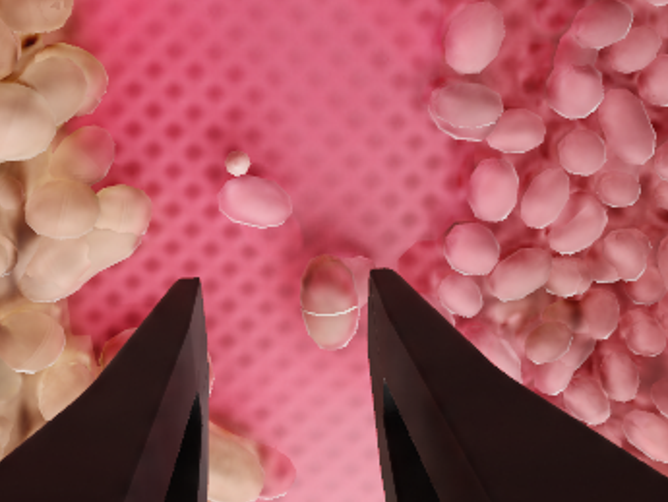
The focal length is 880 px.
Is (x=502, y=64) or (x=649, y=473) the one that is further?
(x=502, y=64)

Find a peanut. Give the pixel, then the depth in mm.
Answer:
[328,272], 180 mm

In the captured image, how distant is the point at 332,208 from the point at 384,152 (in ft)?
0.053

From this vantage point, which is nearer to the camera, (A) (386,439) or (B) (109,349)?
(A) (386,439)

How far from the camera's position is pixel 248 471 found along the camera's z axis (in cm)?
19.2

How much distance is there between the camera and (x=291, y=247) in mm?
190

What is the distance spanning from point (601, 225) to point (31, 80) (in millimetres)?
114

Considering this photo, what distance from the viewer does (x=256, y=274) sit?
0.192m

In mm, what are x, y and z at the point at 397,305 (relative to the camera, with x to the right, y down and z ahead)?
(7, 6, 100)

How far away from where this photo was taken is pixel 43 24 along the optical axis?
16.1 centimetres

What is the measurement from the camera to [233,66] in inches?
6.99

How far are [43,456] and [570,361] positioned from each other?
0.144 m

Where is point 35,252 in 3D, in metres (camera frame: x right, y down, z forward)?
(-0.060, 0.001, 0.174)

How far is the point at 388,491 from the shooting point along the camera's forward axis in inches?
4.28

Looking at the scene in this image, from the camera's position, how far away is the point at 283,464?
0.668 feet

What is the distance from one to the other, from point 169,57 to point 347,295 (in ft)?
0.199

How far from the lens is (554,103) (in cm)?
17.4

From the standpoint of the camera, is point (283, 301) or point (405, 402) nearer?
point (405, 402)
